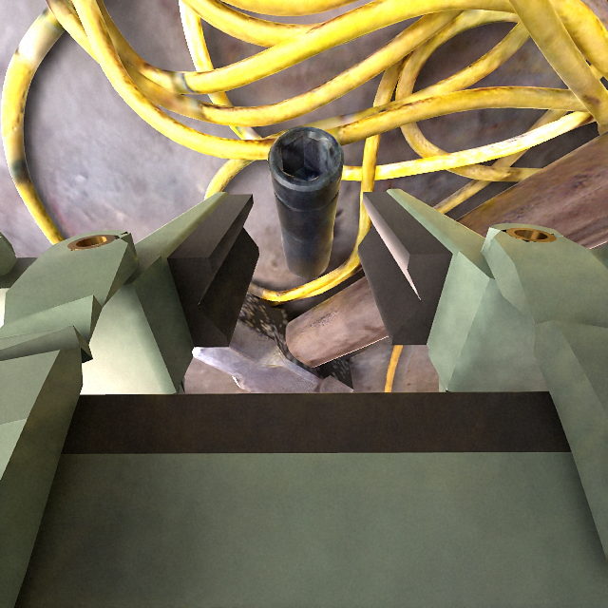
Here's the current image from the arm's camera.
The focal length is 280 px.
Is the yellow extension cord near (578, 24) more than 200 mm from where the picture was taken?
Nope.
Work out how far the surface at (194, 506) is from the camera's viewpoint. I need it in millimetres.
17 mm.
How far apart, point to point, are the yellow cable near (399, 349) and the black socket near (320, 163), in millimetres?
161 mm.
